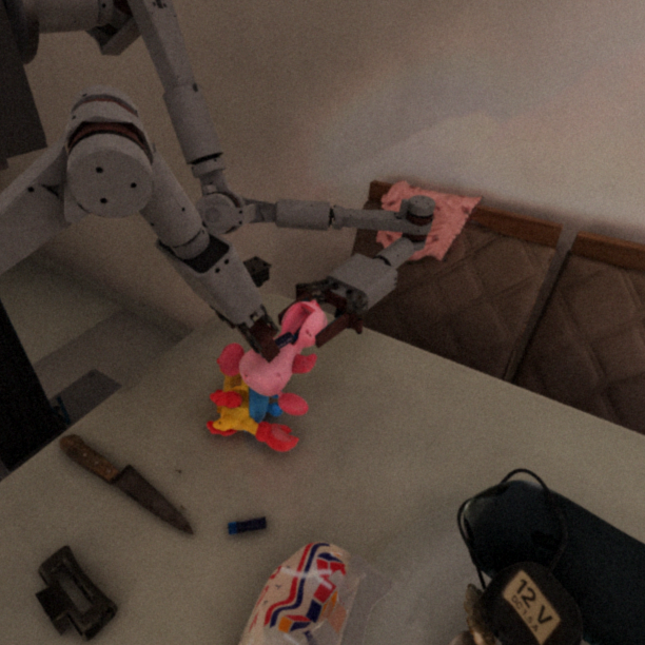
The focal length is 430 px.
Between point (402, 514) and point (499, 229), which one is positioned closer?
point (402, 514)

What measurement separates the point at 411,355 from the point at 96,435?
1.864 feet

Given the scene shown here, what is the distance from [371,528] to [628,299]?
65.7cm

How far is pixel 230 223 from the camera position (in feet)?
2.222

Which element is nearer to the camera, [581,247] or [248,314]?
[248,314]

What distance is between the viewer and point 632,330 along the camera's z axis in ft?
2.856

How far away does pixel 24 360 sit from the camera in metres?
0.938

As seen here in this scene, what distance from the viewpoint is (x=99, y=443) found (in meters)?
0.663

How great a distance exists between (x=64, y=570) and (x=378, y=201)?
2.997 ft

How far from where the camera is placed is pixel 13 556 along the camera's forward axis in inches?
21.00

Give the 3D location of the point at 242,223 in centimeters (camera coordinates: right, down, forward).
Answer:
(-12.9, -15.9, 67.7)

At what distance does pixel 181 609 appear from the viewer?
507 millimetres

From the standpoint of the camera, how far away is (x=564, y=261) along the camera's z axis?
0.896 metres

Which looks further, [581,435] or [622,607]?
[581,435]

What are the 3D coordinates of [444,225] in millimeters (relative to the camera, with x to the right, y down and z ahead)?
(267, -218, 968)

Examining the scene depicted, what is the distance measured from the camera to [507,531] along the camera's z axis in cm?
51.7

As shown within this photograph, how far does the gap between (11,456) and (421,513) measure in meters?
0.953
